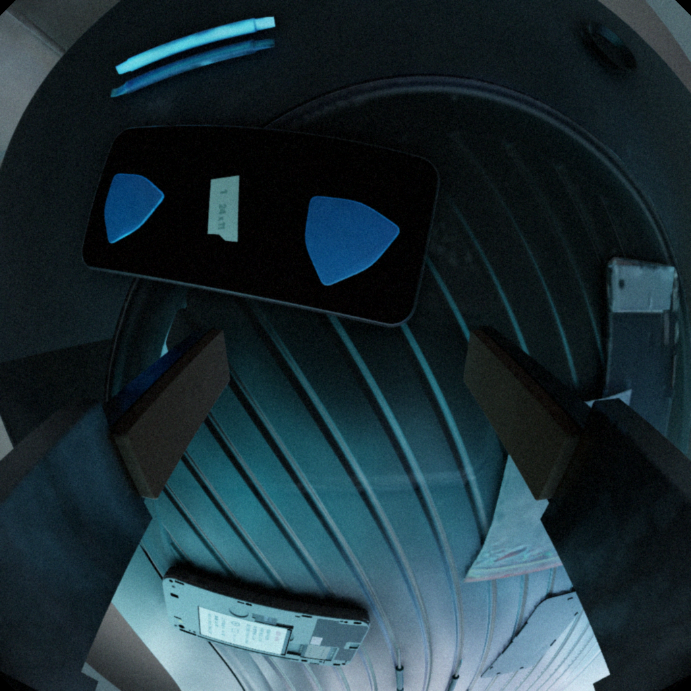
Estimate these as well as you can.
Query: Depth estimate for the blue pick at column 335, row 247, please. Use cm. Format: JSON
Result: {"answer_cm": 10.6}
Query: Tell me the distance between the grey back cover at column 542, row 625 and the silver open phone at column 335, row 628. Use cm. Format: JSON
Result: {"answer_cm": 15.8}
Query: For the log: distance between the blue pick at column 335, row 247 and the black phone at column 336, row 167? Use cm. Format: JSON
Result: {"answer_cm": 3.0}
